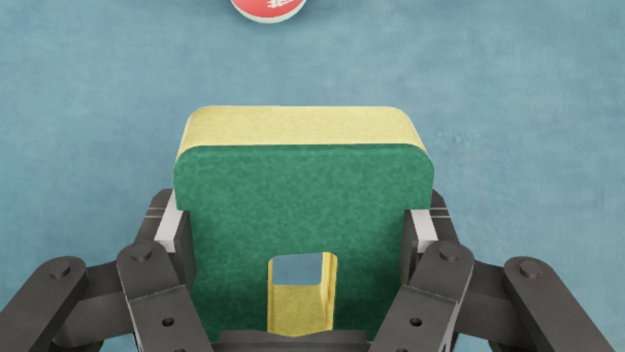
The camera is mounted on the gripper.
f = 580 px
From the lens, the spot at x=481, y=274 is about 14.4 cm away.
Seen from the camera, the spot at x=464, y=315 lies at a depth of 14.2 cm.
Comparing the spot at x=255, y=264 with the spot at x=321, y=302, the nearer to the camera is the spot at x=255, y=264.
Relative to the camera, the spot at x=275, y=252 sits at a depth of 16.8 cm.
In camera coordinates, the spot at x=171, y=255 has a depth of 15.0 cm.
